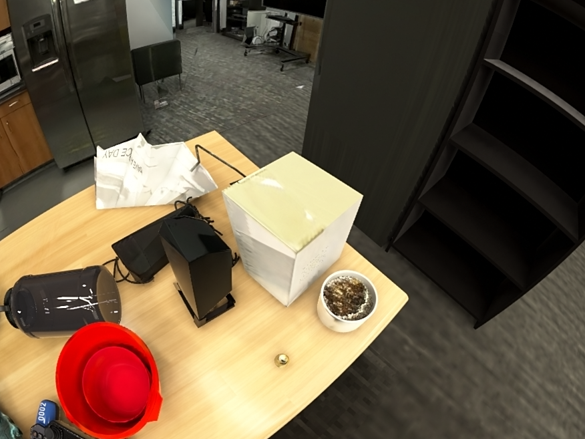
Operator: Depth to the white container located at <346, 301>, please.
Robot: 37.5cm
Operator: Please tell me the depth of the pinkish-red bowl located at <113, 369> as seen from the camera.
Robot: 30.2cm
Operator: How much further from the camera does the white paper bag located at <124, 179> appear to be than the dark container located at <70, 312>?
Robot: 22.9cm
